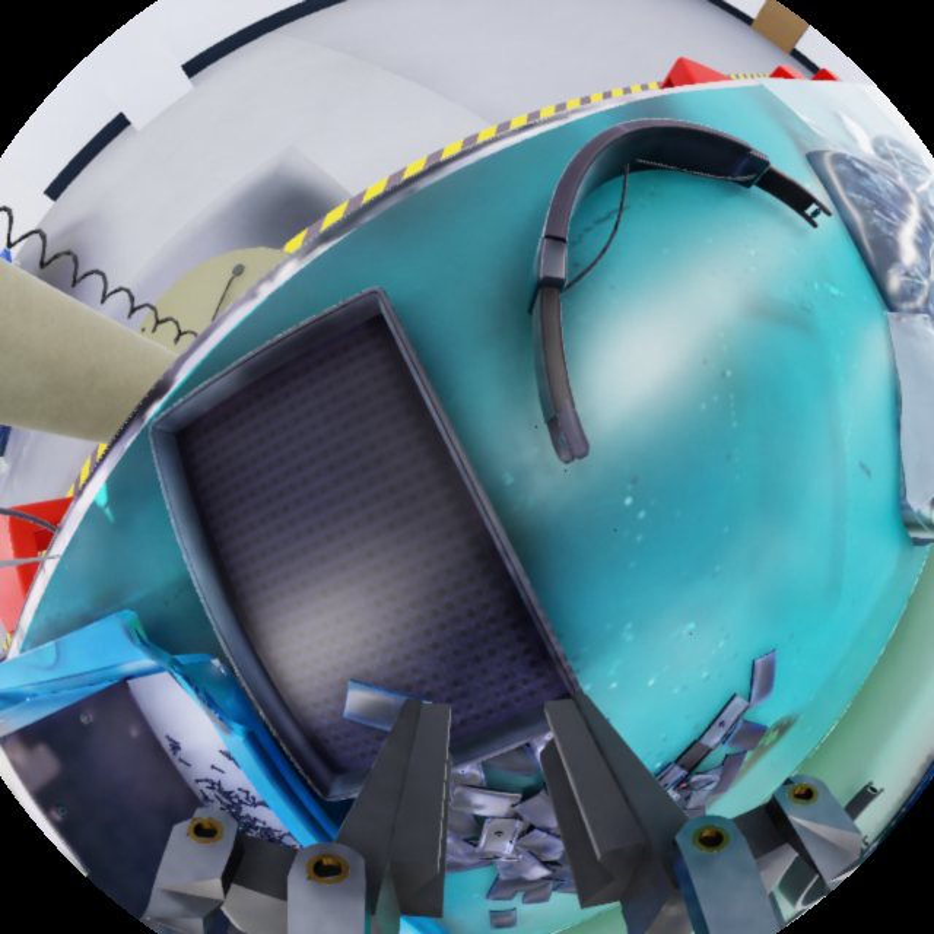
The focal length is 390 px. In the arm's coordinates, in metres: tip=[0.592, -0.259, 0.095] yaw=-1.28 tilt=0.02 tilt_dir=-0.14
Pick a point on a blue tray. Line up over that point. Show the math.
Blue tray: at (184, 704)
Where the gripper would land: (492, 699)
Error right in the picture: about -0.133 m
Error up in the picture: about -0.028 m
Picture right, in the arm's axes = (cos(yaw), sin(yaw)) = (cos(-1.28), sin(-1.28)) = (0.287, -0.958)
Picture up, in the arm's axes = (-sin(yaw), cos(yaw)) = (0.958, 0.287)
Move = error right * picture right + error up * picture up = -0.133 * (0.287, -0.958) + (-0.028) * (0.958, 0.287) = (-0.065, 0.119) m
Goal = tip + move = (0.592, -0.259) + (-0.065, 0.119) = (0.527, -0.140) m
Length of the move = sqrt((-0.065)^2 + 0.119^2) = 0.136 m
Lined up to begin with (within 0.02 m)? 0.136 >= 0.02, so no
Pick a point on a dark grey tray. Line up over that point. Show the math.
Dark grey tray: at (282, 521)
Where the gripper would land: (492, 699)
Error right in the picture: about -0.068 m
Error up in the picture: about 0.058 m
Picture right, in the arm's axes = (cos(yaw), sin(yaw)) = (cos(-1.28), sin(-1.28)) = (0.287, -0.958)
Picture up, in the arm's axes = (-sin(yaw), cos(yaw)) = (0.958, 0.287)
Move = error right * picture right + error up * picture up = -0.068 * (0.287, -0.958) + 0.058 * (0.958, 0.287) = (0.036, 0.082) m
Goal = tip + move = (0.592, -0.259) + (0.036, 0.082) = (0.628, -0.177) m
Length of the move = sqrt(0.036^2 + 0.082^2) = 0.090 m
Lined up to begin with (within 0.02 m)? 0.090 >= 0.02, so no
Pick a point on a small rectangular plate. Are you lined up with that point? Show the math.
Small rectangular plate: at (763, 677)
Where the gripper would land: (492, 699)
Error right in the picture: about 0.128 m
Error up in the picture: about -0.021 m, after correcting for the viewing angle (in raw pixels, the point is above the landing spot)
Picture right, in the arm's axes = (cos(yaw), sin(yaw)) = (cos(-1.28), sin(-1.28)) = (0.287, -0.958)
Picture up, in the arm's axes = (-sin(yaw), cos(yaw)) = (0.958, 0.287)
Move = error right * picture right + error up * picture up = 0.128 * (0.287, -0.958) + (-0.021) * (0.958, 0.287) = (0.017, -0.129) m
Goal = tip + move = (0.592, -0.259) + (0.017, -0.129) = (0.609, -0.388) m
Length of the move = sqrt(0.017^2 + (-0.129)^2) = 0.130 m
Lined up (within 0.02 m)? 0.130 >= 0.02, so no
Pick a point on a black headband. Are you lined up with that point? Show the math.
Black headband: at (747, 168)
Where the gripper would land: (492, 699)
Error right in the picture: about 0.148 m
Error up in the picture: about 0.242 m
Picture right, in the arm's axes = (cos(yaw), sin(yaw)) = (cos(-1.28), sin(-1.28)) = (0.287, -0.958)
Picture up, in the arm's axes = (-sin(yaw), cos(yaw)) = (0.958, 0.287)
Move = error right * picture right + error up * picture up = 0.148 * (0.287, -0.958) + 0.242 * (0.958, 0.287) = (0.274, -0.072) m
Goal = tip + move = (0.592, -0.259) + (0.274, -0.072) = (0.866, -0.331) m
Length of the move = sqrt(0.274^2 + (-0.072)^2) = 0.283 m
Lined up (within 0.02 m)? 0.283 >= 0.02, so no
